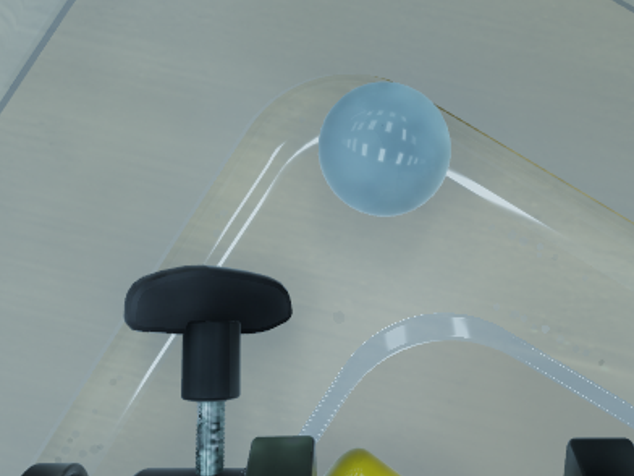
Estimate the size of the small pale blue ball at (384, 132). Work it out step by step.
Physical size ≈ 2.4 cm
Opposite edges: (384, 81), (384, 216)
Apparent size = 216 - 81 = 135 px
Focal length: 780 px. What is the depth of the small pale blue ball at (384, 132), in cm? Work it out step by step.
Distance from the camera = focal length * physical size / apparent size = 780 * 2.4 / 135 = 13.9 cm
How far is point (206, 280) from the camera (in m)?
0.140
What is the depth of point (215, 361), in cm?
13.9
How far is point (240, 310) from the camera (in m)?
0.145
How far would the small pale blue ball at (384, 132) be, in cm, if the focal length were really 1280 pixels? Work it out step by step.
Distance from the camera = focal length * physical size / apparent size = 1280 * 2.4 / 135 = 22.8 cm
